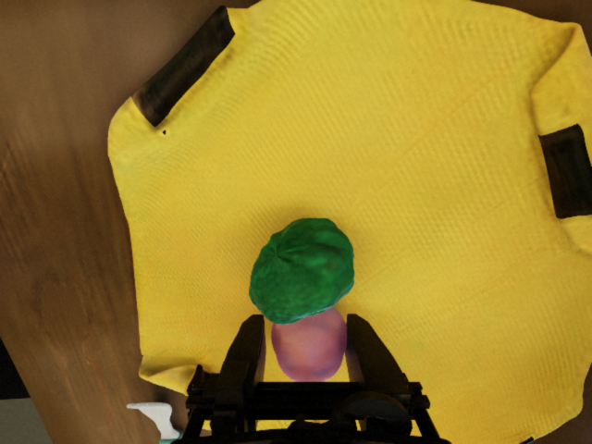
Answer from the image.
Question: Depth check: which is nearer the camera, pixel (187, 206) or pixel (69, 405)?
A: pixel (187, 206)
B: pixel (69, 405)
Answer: A

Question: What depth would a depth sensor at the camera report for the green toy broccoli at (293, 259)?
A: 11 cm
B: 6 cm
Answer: A

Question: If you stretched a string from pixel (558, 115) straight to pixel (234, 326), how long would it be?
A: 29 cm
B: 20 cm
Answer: B

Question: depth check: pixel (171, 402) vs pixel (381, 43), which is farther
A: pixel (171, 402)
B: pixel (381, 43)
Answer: A

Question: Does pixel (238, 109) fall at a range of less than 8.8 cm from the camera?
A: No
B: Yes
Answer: A

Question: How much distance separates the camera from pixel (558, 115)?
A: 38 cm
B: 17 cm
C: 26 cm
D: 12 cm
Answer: D

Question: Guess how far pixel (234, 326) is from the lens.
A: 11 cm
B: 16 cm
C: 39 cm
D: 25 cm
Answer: B

